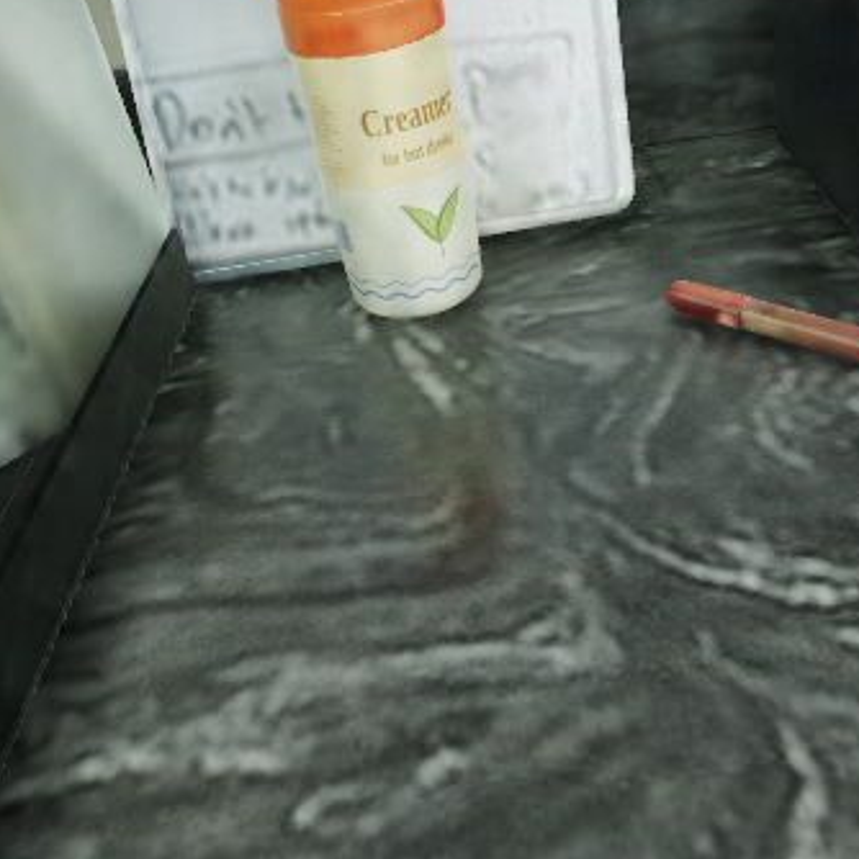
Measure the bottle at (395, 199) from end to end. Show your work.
Physical size: about 13.2 cm
Opposite edges: (369, 54), (417, 316)
Size in the image = sqrt((417 - 369)^2 + (316 - 54)^2) = 266 px
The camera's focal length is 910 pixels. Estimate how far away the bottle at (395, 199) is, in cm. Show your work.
Depth = focal length * physical size / size in the image = 910 * 13.2 / 266 = 45.2 cm
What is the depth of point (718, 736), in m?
0.264
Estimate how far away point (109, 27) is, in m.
0.572
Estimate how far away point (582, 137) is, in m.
0.513
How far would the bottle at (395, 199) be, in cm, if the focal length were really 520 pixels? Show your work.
Depth = focal length * physical size / size in the image = 520 * 13.2 / 266 = 25.8 cm
